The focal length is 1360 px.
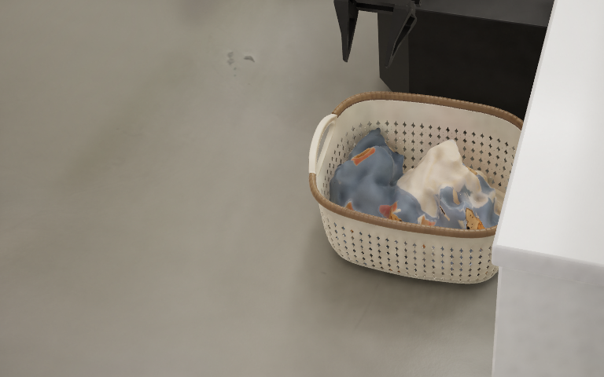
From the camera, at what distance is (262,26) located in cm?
226.5

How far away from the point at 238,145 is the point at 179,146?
0.302ft

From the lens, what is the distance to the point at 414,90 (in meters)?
2.023

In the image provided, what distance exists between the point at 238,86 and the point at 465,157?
389 mm

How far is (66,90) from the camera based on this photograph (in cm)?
219.8

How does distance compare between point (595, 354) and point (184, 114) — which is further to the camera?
point (184, 114)

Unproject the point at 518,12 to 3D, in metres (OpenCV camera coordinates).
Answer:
(0.300, -0.245, 1.881)

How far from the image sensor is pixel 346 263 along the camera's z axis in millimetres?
1932

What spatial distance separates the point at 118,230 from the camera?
2.000m

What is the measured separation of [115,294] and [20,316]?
13.5 cm

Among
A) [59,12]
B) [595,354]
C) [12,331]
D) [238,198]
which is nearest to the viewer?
[595,354]

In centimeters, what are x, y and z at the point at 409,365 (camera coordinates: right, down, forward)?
(14.4, 23.7, 181.4)

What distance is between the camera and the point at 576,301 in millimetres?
923

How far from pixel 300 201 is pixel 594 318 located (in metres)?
1.103

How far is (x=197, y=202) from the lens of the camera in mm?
2025

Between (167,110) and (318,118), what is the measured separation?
24.3 cm

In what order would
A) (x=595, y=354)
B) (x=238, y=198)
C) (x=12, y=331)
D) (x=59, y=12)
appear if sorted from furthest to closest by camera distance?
(x=59, y=12), (x=238, y=198), (x=12, y=331), (x=595, y=354)

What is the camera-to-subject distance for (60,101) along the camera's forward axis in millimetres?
2182

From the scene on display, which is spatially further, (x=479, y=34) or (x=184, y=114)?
(x=184, y=114)

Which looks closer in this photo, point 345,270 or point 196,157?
point 345,270

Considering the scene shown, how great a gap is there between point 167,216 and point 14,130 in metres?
0.318

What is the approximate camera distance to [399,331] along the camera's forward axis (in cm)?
185.1

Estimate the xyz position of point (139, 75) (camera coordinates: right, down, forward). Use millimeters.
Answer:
(-264, -185, 2210)
